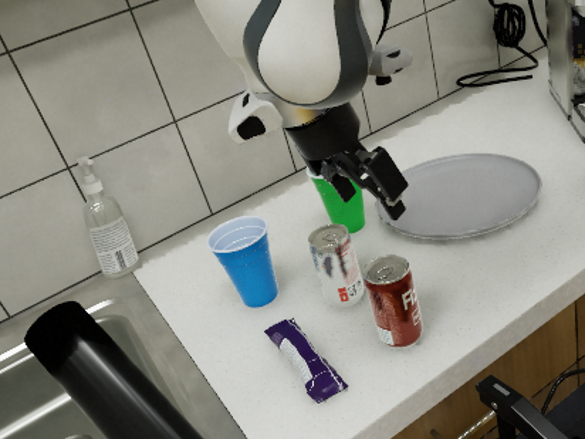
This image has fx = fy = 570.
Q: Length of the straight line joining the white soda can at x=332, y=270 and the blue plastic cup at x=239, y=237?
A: 17.4 centimetres
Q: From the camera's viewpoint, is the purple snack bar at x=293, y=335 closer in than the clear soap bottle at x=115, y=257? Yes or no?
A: yes
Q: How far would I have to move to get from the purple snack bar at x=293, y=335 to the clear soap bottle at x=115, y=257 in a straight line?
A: 42.6 centimetres
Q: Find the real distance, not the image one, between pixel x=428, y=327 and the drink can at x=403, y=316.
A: 6.8 centimetres
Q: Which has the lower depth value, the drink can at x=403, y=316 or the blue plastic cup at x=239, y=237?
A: the drink can
